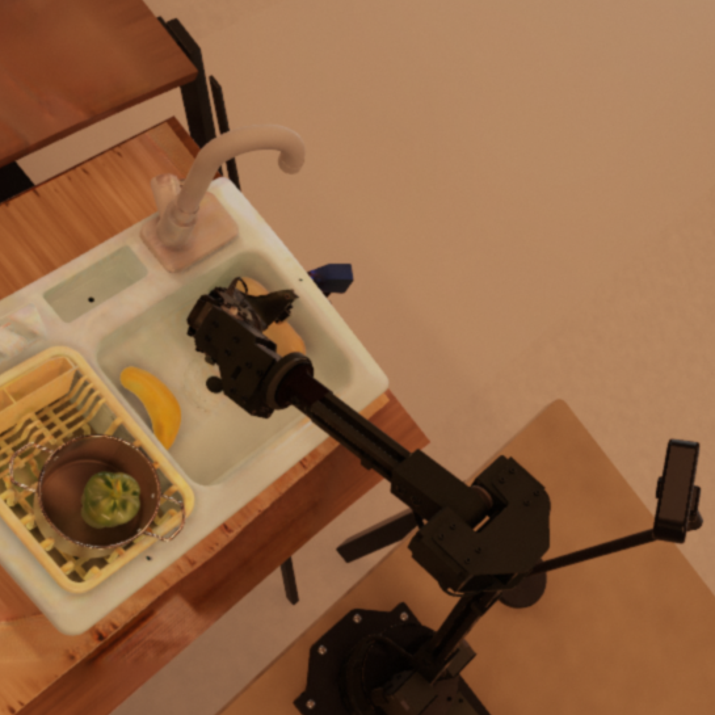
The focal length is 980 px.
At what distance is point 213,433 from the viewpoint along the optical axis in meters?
0.958

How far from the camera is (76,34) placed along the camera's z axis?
989mm

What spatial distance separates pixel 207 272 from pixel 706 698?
0.768m

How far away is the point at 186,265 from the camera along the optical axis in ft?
3.075

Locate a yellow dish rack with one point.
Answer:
(55, 371)

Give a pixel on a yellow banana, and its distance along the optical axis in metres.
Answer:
(171, 419), 0.916 metres

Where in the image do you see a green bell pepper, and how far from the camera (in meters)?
(123, 503), 0.828 meters

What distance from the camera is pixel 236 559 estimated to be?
3.152 ft

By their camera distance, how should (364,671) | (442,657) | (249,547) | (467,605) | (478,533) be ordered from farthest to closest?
(249,547) → (364,671) → (442,657) → (467,605) → (478,533)

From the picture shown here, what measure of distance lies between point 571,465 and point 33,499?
616 mm

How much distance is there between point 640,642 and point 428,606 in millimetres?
285

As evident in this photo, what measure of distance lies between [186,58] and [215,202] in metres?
0.163

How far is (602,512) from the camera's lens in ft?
3.816

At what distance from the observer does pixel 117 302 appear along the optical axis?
0.906 metres

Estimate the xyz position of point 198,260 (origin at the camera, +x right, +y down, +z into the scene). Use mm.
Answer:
(-147, -89, 950)

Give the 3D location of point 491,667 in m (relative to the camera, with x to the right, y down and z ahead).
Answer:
(0.145, 0.337, 1.035)

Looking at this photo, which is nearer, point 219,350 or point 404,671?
point 219,350

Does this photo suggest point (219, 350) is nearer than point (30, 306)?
Yes

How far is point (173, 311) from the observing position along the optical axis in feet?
3.231

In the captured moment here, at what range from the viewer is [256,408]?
0.768 m
